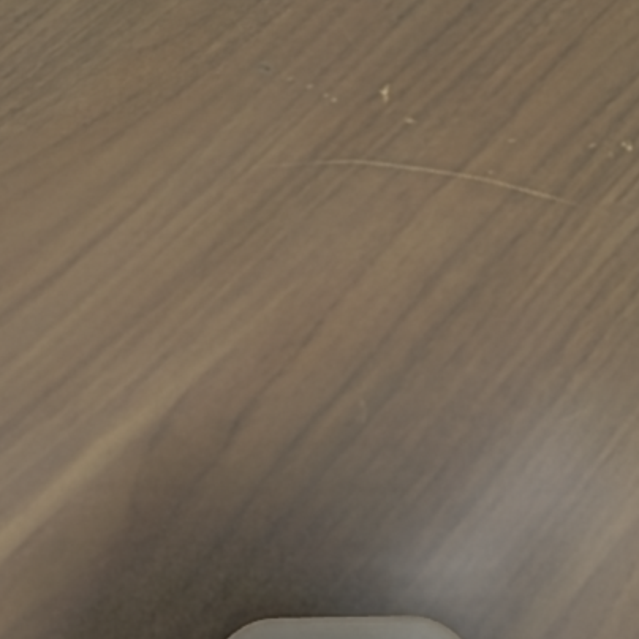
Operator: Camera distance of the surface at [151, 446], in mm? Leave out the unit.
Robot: 186
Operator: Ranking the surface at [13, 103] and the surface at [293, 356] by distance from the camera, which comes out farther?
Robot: surface at [13, 103]
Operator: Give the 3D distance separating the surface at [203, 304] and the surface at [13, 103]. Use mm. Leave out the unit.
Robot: 89
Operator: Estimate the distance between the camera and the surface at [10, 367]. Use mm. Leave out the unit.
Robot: 194
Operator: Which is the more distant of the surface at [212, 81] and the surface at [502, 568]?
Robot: surface at [212, 81]
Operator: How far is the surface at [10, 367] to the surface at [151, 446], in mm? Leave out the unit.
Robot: 44
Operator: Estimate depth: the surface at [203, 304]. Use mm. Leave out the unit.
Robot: 202
